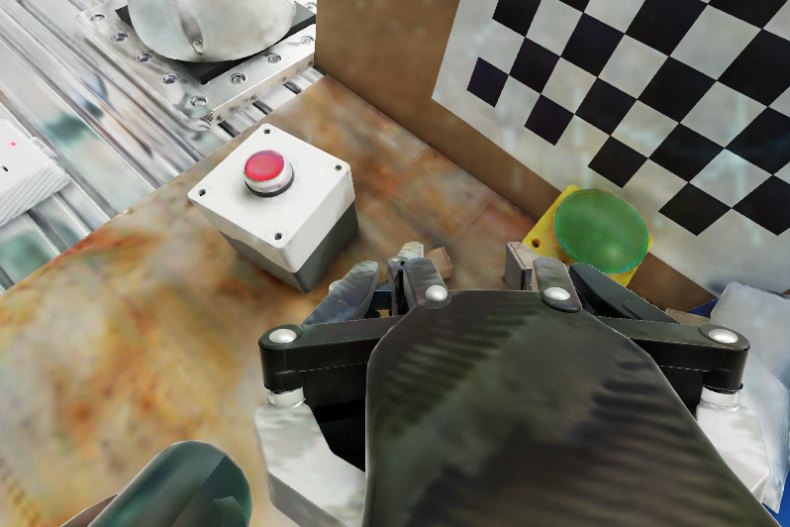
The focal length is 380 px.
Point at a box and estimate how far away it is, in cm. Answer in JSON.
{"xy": [250, 196], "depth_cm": 23.8}
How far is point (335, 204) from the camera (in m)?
0.26
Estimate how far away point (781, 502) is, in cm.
18.0
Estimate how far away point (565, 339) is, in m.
0.08
